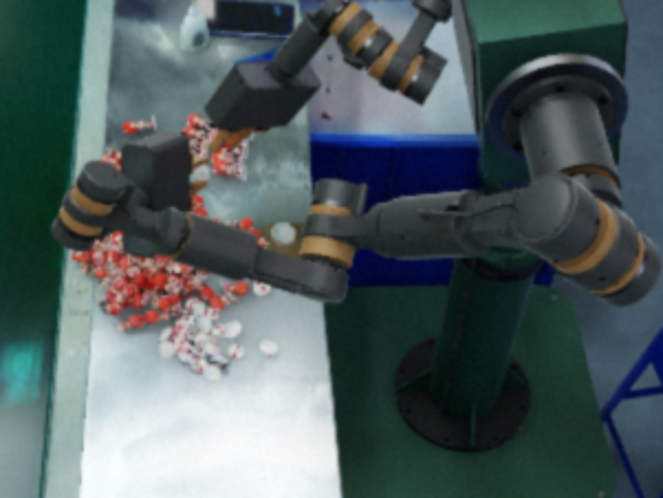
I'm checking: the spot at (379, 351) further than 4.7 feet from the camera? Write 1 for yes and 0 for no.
1
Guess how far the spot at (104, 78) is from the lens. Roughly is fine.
7 feet
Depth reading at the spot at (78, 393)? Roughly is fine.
5 feet
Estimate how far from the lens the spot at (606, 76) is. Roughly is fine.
5 feet
